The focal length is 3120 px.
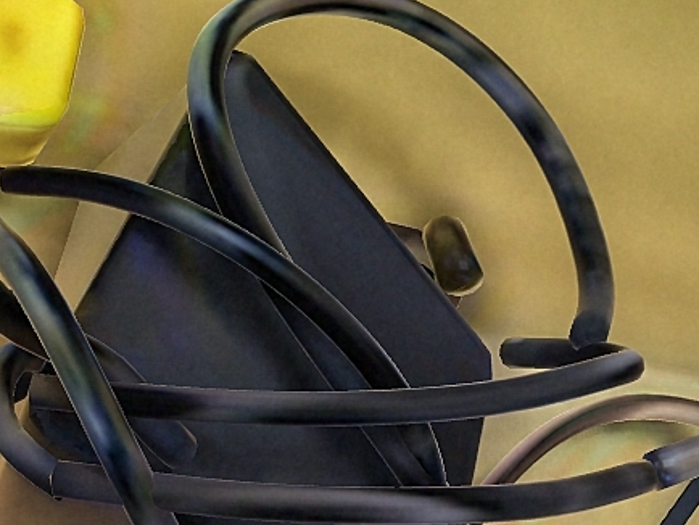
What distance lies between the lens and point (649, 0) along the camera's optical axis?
45.6cm

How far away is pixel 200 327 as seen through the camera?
0.37m

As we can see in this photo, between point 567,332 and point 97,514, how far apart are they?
0.09m

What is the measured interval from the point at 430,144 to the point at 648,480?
0.08 metres

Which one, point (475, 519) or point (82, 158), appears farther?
point (82, 158)

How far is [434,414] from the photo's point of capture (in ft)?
1.15

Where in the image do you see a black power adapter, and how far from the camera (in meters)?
(227,242), 0.359 meters

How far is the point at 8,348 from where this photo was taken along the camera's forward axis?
358mm

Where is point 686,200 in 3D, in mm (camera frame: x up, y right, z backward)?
(9, 48, -448)

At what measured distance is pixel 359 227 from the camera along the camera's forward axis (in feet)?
1.25

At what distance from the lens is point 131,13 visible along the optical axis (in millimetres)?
434

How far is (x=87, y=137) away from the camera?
1.401 ft

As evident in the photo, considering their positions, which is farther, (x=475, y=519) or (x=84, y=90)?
(x=84, y=90)

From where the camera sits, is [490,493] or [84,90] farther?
[84,90]

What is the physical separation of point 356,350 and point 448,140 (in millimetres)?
90

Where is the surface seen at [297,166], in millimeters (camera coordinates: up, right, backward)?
(12, -6, -379)

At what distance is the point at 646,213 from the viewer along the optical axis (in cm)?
44.6

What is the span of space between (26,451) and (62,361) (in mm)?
14
